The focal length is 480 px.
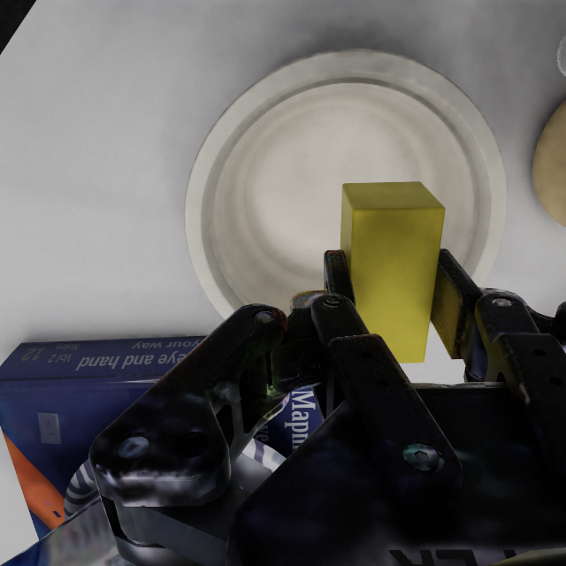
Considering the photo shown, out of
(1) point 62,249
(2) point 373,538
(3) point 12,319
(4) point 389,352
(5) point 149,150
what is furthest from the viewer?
(3) point 12,319

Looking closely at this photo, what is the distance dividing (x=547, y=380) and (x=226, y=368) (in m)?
0.062

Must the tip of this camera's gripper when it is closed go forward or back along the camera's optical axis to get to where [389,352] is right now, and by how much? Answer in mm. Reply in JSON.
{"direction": "back", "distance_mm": 73}

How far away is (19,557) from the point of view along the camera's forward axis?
0.230m

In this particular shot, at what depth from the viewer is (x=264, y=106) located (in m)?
0.213

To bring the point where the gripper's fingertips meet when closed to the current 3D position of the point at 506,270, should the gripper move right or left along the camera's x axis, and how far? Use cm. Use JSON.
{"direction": "right", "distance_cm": 10.8}

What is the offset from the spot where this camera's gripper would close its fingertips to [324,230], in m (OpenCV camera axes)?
(-0.011, -0.030, 0.121)

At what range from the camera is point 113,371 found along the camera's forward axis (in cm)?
28.9

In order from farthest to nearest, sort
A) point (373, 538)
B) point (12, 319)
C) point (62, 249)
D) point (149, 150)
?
point (12, 319) → point (62, 249) → point (149, 150) → point (373, 538)

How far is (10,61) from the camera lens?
9.84 inches

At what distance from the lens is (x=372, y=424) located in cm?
8.0

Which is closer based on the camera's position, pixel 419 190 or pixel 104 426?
pixel 419 190

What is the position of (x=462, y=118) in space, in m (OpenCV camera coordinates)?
(0.078, -0.072, 0.209)

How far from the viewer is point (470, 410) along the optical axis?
9.1cm

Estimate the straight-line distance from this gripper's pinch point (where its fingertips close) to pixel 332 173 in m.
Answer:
0.122

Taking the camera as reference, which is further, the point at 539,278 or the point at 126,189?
the point at 539,278

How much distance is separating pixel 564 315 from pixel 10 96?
279 millimetres

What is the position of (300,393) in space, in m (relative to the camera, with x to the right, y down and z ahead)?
(0.010, 0.067, 0.290)

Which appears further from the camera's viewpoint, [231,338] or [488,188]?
[488,188]

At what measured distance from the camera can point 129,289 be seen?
0.308 m

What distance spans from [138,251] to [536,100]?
0.246 metres

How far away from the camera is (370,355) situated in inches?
3.85

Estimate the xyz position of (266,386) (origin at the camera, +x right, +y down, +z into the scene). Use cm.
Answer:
(-0.4, 2.6, 12.3)

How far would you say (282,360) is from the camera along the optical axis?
0.393ft

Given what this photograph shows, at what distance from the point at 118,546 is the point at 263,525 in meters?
0.037

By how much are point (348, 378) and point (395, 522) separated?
0.028 metres

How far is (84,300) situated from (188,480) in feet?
0.854
